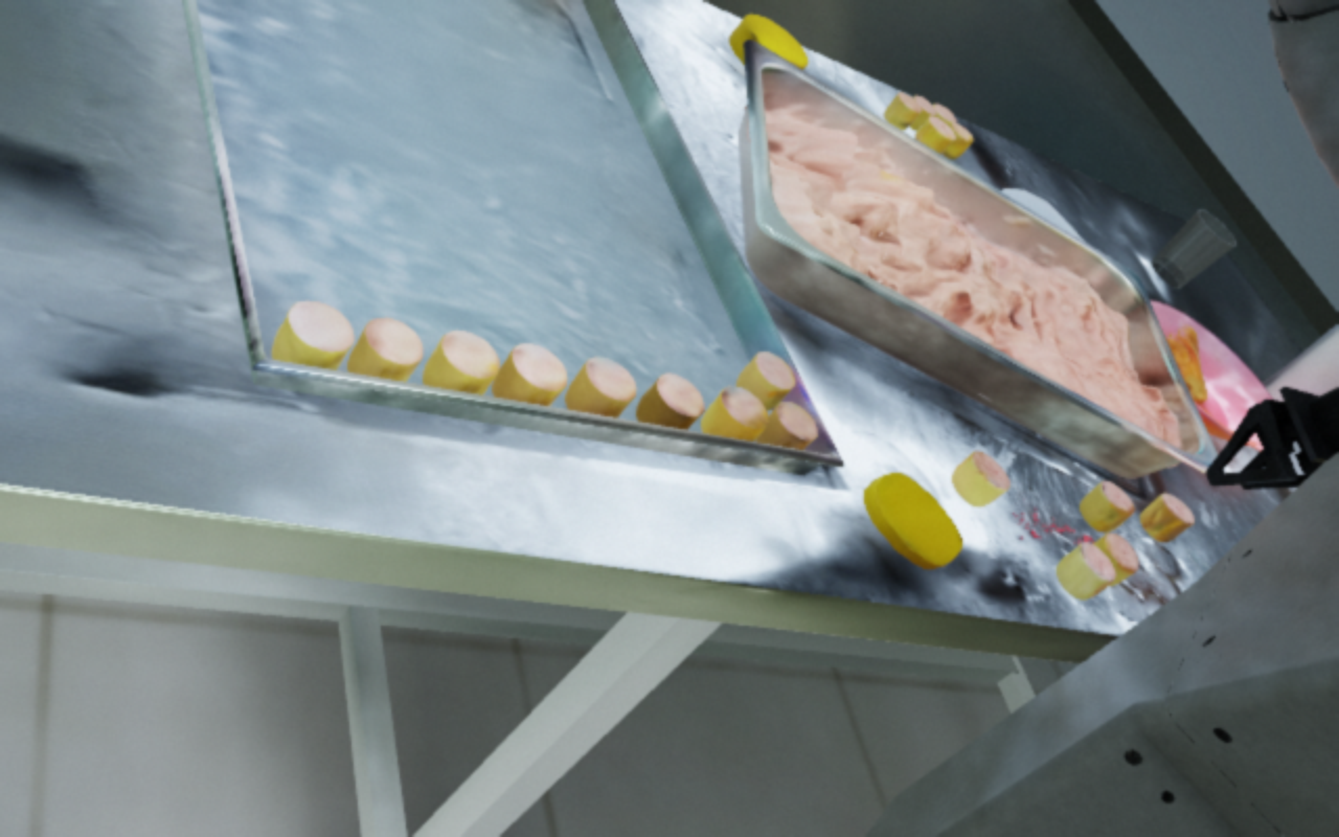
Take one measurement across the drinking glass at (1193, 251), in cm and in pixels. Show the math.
True size ~ 10.4 cm
Endpoints: (1165, 280), (1221, 224)
Size in the image = sqrt((1221 - 1165)**2 + (280 - 224)**2) = 79 px
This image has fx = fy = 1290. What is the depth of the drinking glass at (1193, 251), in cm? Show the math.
Distance from the camera = focal length * true size / size in the image = 1290 * 10.4 / 79 = 169.8 cm
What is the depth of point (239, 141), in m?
0.828
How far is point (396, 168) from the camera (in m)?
0.903
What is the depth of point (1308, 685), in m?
0.455
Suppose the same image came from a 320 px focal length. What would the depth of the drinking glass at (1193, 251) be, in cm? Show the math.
Distance from the camera = focal length * true size / size in the image = 320 * 10.4 / 79 = 42.1 cm
